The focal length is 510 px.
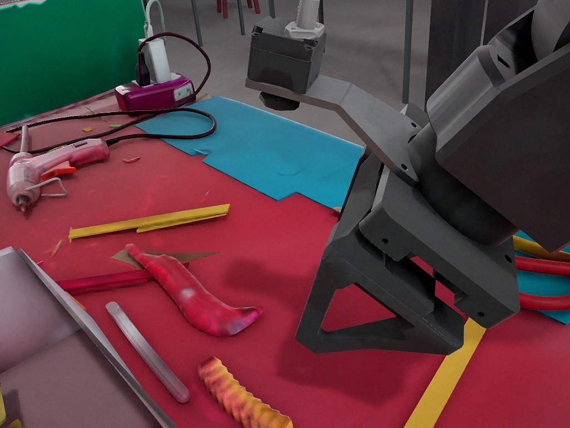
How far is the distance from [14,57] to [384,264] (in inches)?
26.98

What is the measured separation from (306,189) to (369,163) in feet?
0.891

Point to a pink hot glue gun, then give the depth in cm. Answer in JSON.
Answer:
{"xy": [24, 195], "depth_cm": 50.6}

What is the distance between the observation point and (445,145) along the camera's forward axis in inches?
6.77

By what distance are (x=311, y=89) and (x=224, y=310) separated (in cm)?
19.6

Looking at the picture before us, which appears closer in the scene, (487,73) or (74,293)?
(487,73)

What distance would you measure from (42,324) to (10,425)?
9.8 centimetres

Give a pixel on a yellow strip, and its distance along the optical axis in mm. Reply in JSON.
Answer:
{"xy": [179, 215], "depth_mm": 465}

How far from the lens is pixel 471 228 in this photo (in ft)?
0.637

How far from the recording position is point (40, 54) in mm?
714

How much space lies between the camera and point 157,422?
0.958 feet

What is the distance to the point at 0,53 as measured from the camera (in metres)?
0.682

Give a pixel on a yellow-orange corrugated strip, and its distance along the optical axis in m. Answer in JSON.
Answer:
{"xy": [243, 403], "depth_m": 0.286}

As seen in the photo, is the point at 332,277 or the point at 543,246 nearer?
the point at 543,246

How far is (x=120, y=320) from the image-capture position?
358 millimetres

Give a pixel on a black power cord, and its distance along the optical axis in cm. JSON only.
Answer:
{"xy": [141, 73], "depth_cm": 70.7}

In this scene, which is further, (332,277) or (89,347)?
(89,347)

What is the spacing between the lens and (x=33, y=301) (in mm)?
329

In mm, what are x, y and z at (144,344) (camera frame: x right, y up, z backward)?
(-92, -86, -337)

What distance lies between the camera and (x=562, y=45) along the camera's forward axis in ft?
0.497

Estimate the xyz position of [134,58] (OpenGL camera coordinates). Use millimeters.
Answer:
(-235, 244, -804)
